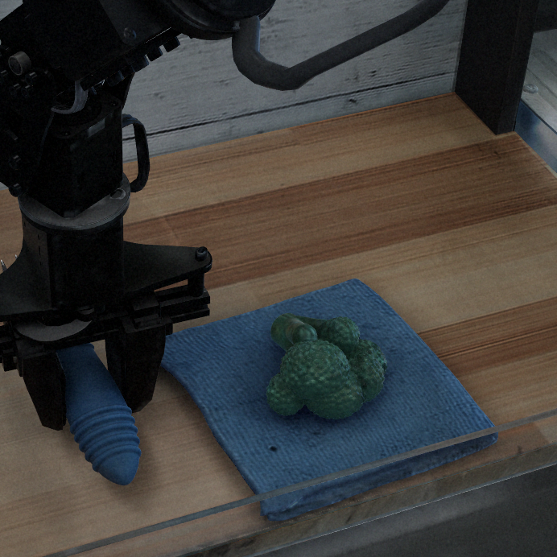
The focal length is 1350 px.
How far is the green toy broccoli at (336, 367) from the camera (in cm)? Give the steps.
True size: about 4.4 cm
Opposite edges: (280, 363), (386, 371)
Apparent size = sqrt((386 - 280)^2 + (371 - 363)^2) = 106 px
Distance from the camera = focal length * true size / apparent size = 1350 * 4.4 / 106 = 56.0 cm
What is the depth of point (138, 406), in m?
0.537
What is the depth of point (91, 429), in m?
0.516
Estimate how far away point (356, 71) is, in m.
0.721
